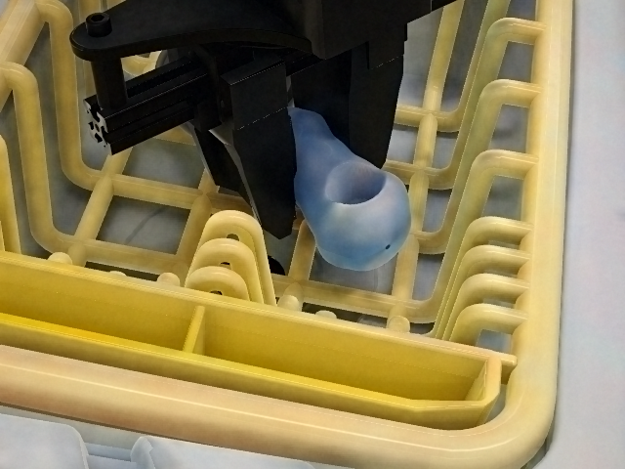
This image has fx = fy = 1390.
Judging by depth only, is the surface at x=565, y=57 nearer to the viewer than the surface at x=48, y=318? Answer yes or no.
no
From this vantage point, how far off is the yellow basket at pixel x=349, y=412 in inches?
9.6 inches
From this vantage point, how far off is the surface at x=57, y=22 in inches?
12.7 inches
Camera distance of the surface at x=526, y=455 in inches?
9.7 inches
depth of the surface at x=22, y=160
Answer in inches.
12.6 inches
